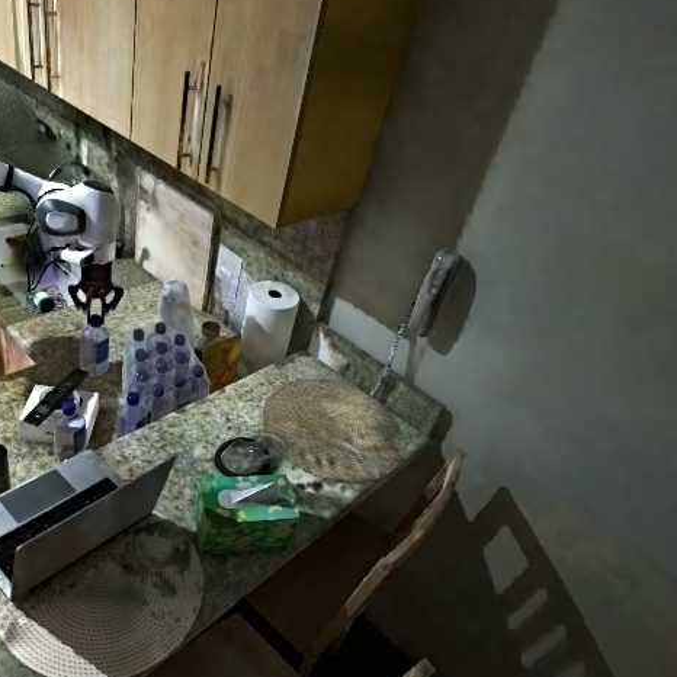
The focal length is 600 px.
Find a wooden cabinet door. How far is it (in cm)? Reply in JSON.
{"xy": [279, 42], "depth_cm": 117.7}
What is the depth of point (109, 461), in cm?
135.8
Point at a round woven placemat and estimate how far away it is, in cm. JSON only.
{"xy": [327, 430], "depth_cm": 156.6}
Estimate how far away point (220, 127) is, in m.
1.368
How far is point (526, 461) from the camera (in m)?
1.476
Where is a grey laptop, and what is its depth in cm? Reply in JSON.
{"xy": [47, 544], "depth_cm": 97.5}
